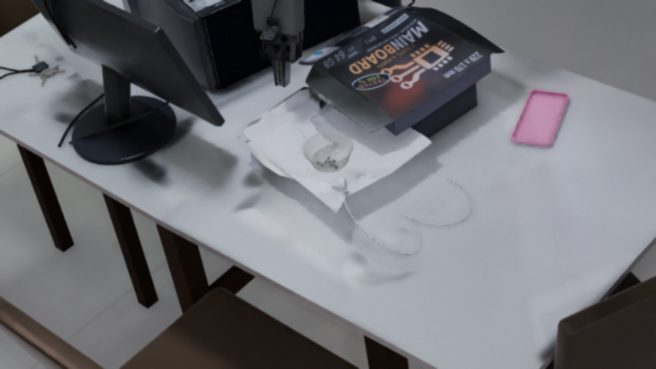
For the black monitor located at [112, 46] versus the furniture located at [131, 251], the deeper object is the furniture.
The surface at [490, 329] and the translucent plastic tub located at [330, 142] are 0.52 m apart.
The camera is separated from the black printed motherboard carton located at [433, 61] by 2.38 m.
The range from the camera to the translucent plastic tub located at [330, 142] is 2.31 m.
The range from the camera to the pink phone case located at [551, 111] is 2.39 m.
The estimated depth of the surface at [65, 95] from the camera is 2.65 m.
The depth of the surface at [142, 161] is 2.44 m.
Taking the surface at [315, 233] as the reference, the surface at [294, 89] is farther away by 0.35 m.
